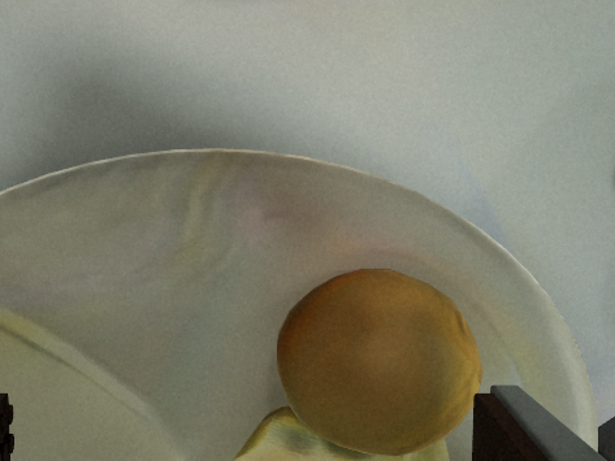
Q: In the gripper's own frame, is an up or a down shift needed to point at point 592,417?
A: down
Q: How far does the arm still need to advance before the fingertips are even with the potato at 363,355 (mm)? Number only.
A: 86
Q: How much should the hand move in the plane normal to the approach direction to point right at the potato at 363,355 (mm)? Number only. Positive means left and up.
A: (-32, -12)
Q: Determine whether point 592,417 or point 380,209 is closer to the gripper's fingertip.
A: point 380,209
